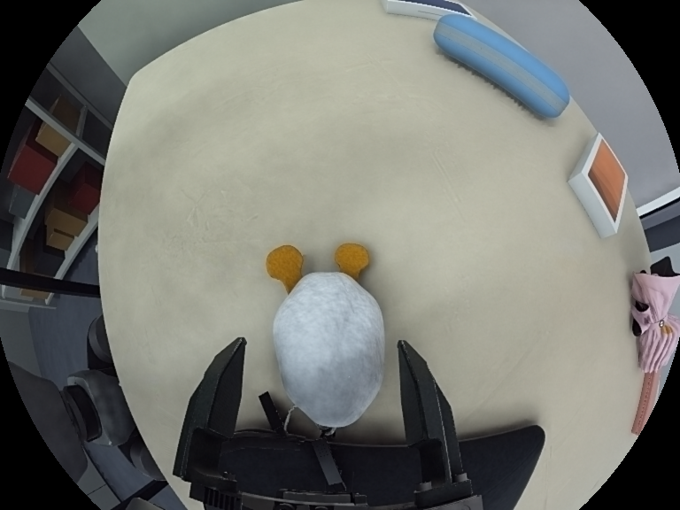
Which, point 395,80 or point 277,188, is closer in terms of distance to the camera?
point 277,188

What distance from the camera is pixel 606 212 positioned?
0.15 meters

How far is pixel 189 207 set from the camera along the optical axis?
0.19m

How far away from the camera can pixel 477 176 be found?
0.19 m

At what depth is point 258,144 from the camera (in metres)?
0.20

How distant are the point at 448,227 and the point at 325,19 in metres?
0.39

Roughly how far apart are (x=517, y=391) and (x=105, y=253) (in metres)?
0.44

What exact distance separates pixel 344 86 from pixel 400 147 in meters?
0.10

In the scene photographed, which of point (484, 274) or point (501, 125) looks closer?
point (484, 274)

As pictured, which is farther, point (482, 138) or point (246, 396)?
point (482, 138)

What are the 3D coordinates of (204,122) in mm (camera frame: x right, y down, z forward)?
(-152, -148, 211)

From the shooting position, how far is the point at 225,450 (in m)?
0.11

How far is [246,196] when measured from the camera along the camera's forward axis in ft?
0.62

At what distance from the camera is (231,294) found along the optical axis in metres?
0.17

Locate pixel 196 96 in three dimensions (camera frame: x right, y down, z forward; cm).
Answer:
(-18.5, -20.3, 22.4)

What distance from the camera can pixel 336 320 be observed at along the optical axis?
0.11 meters

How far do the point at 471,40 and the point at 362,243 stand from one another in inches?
11.23
